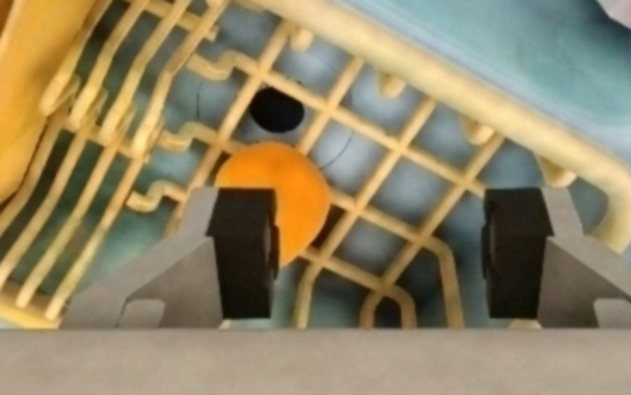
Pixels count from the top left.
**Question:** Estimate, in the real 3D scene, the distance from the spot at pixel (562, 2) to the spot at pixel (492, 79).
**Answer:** 2.3 in

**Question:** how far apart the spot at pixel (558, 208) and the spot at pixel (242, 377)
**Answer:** 2.6 in

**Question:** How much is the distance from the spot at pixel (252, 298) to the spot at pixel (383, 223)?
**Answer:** 5.8 in

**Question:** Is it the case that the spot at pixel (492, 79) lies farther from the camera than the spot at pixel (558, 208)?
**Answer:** Yes

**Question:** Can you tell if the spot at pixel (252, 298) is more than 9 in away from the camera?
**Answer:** No

